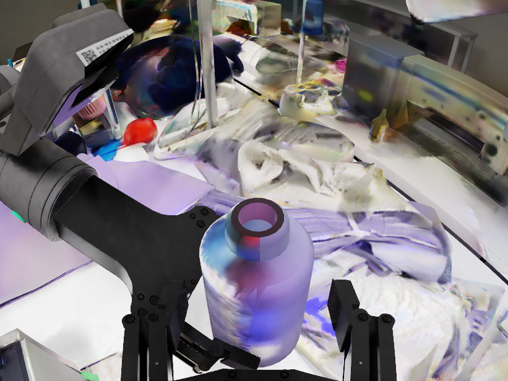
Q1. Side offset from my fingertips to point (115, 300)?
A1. 242mm to the left

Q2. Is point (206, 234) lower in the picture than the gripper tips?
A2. No

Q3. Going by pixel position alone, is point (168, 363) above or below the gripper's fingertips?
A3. Below

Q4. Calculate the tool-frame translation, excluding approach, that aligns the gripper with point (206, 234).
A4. 24mm to the left and 24mm up

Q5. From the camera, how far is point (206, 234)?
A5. Approx. 145mm

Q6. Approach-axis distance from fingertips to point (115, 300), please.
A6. Approx. 247mm

